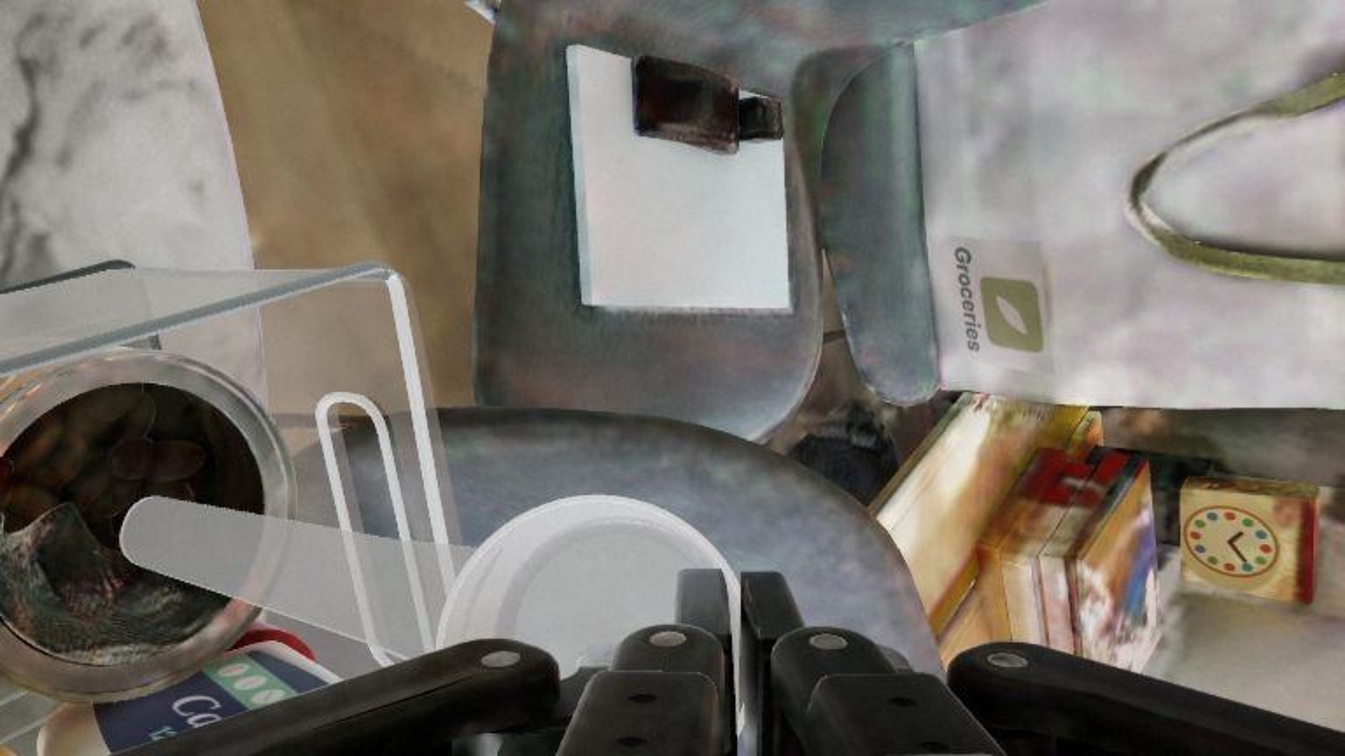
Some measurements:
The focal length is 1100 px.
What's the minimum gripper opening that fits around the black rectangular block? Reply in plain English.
The estimated width of the black rectangular block is 7 centimeters.
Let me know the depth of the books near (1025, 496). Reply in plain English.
The depth of the books near (1025, 496) is 160 centimeters.
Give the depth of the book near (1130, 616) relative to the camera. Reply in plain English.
The book near (1130, 616) is at a depth of 161 centimeters.
